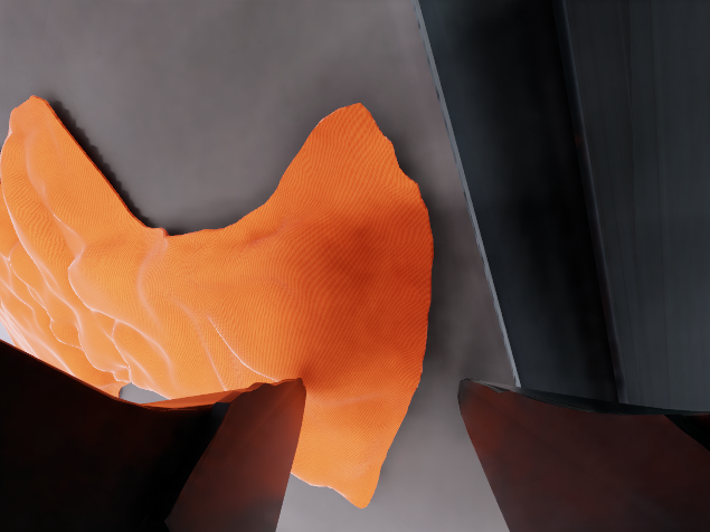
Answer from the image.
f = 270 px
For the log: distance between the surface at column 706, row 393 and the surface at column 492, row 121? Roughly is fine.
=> 4 in.
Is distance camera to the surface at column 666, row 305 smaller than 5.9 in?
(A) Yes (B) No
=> A
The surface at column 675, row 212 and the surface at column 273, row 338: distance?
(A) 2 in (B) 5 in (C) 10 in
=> B
